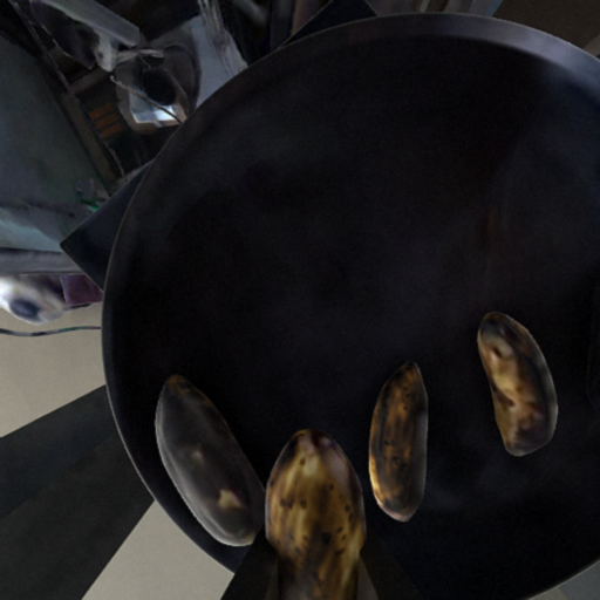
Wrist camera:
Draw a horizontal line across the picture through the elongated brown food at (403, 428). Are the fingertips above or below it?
Below
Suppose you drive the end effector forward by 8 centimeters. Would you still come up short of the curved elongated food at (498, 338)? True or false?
False
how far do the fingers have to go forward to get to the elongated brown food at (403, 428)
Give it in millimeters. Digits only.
33
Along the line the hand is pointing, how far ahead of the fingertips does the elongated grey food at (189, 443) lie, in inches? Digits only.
1.3
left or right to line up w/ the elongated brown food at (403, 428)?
right
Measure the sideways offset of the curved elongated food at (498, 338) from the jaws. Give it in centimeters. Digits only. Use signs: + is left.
-8.8
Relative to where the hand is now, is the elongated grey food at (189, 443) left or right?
left
